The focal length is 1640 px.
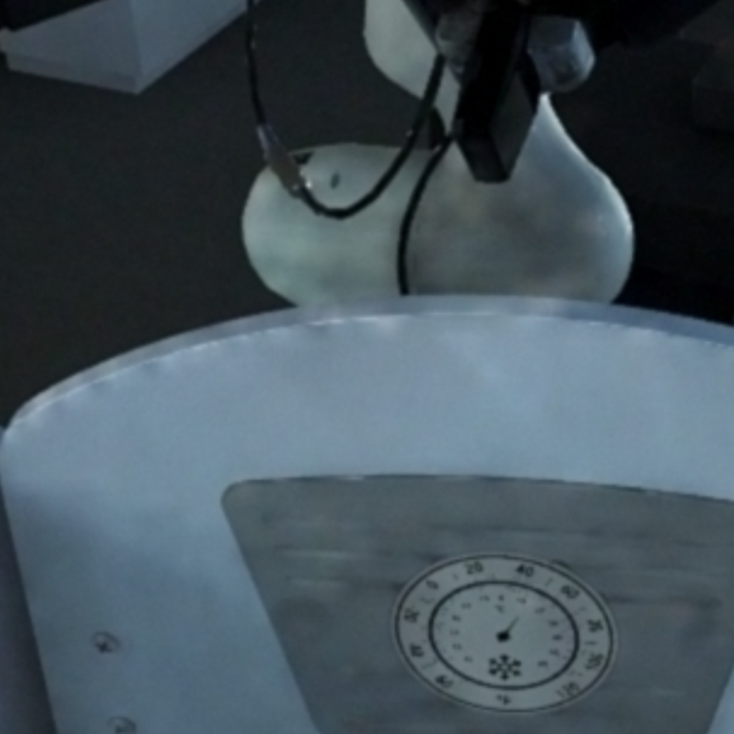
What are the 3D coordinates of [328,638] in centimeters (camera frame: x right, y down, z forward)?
(-1.0, 6.9, 42.8)

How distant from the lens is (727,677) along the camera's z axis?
1.360 ft

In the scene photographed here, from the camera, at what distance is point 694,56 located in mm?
1874

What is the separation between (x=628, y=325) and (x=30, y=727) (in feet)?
0.702

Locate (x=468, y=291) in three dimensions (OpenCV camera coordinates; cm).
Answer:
(6.4, -4.7, 102.8)

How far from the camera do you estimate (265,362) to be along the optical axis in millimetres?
378

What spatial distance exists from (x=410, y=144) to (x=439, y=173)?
29.4 centimetres

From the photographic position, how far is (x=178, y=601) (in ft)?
1.410

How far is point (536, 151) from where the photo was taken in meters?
1.011

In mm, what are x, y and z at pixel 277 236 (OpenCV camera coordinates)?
(-57, -84, 1050)

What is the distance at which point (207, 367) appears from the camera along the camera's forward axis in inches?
15.02

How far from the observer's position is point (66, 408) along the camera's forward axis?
396mm

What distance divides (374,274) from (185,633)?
617mm

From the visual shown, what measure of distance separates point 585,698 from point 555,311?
11.8cm

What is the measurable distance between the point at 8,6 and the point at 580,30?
36.62 inches

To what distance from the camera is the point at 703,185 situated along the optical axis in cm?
165.0

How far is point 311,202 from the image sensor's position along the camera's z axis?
0.807 metres
